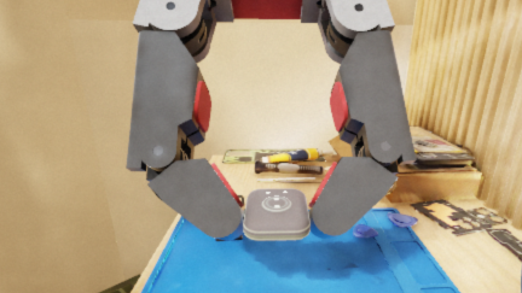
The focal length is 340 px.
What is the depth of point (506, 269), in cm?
27.8
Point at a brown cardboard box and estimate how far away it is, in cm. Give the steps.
Location: (430, 186)
Opposite edges: (433, 169), (434, 200)
Apparent size = sqrt((434 - 433)^2 + (200 - 169)^2) = 31 px
Real size ≈ 3.6 cm
Depth = focal length * real size / apparent size = 340 * 3.6 / 31 = 39.5 cm
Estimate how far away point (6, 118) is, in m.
0.631
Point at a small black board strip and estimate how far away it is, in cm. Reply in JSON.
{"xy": [511, 246], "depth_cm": 30.3}
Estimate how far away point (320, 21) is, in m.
0.258
